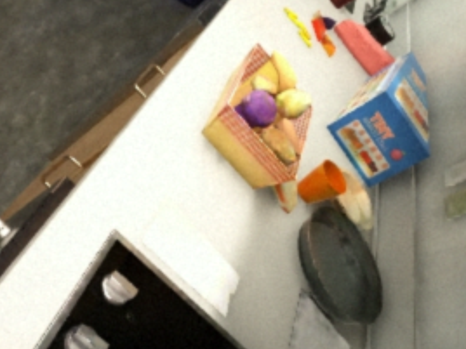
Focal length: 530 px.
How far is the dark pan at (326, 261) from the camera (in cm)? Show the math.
Actual size ≈ 23.5 cm
Edge pixels: (318, 206), (358, 324)
Apparent size = √((358 - 318)² + (324 - 206)²) = 125 px
Depth = focal length · actual size / apparent size = 530 · 23.5 / 125 = 99.6 cm
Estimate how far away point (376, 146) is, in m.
1.33
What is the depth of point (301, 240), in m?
0.98
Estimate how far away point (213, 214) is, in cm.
86.2
